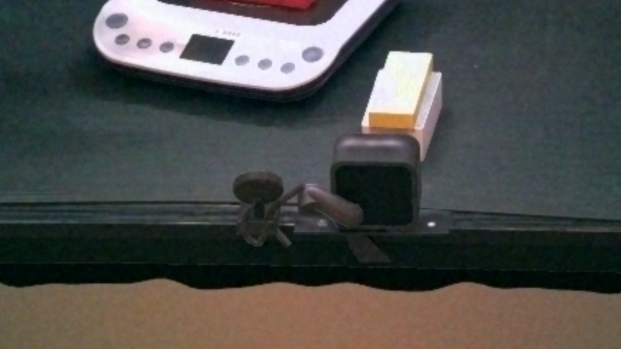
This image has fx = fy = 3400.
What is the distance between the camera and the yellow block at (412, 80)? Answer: 192 cm
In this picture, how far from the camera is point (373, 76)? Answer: 200 cm
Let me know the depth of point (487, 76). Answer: 199 cm
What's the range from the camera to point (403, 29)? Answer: 205 cm
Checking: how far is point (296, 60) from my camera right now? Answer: 196 cm
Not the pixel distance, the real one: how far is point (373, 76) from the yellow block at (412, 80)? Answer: 8 cm
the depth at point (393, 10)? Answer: 207 cm
